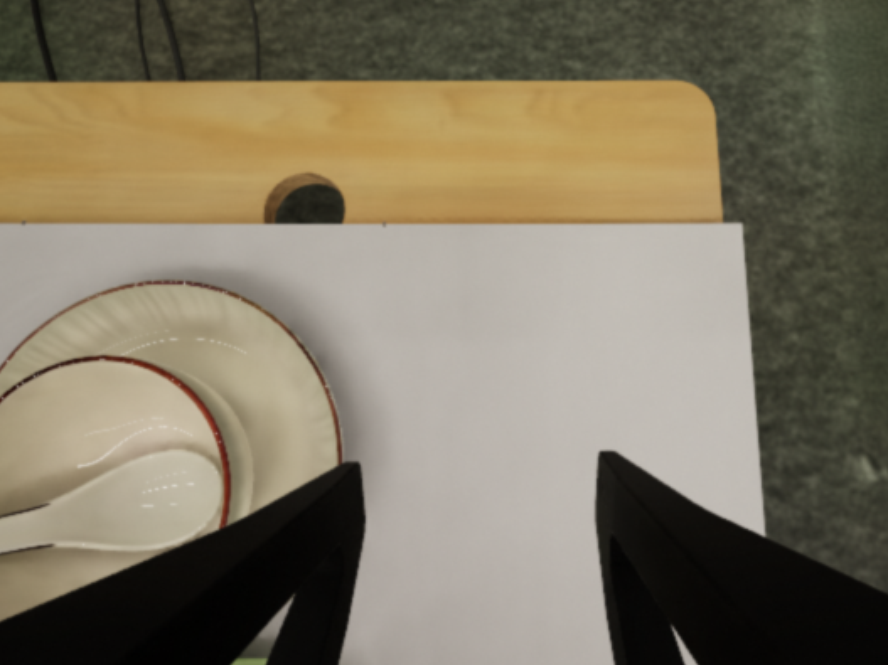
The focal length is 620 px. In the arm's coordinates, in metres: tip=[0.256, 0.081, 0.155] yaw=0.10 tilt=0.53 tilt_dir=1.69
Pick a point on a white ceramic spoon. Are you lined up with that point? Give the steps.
White ceramic spoon: pixel (150, 500)
Spot straight below the gripper: (501, 441)
Offset right in the picture ≈ -0.164 m
Offset up in the picture ≈ -0.027 m
Picture right, in the arm's axes = (cos(yaw), sin(yaw)) = (cos(0.10), sin(0.10)) = (0.995, 0.100)
Picture up, in the arm's axes = (-sin(yaw), cos(yaw)) = (-0.100, 0.995)
Move = offset right × picture right + offset up × picture up = -0.164 × (0.995, 0.100) + (-0.027) × (-0.100, 0.995) = (-0.160, -0.043) m
New position = tip + move = (0.256, 0.081) + (-0.160, -0.043) = (0.096, 0.038) m
Length of the move = √((-0.160)² + (-0.043)²) = 0.166 m
Lined up (within 0.02 m)? 0.166 ≥ 0.02, so no
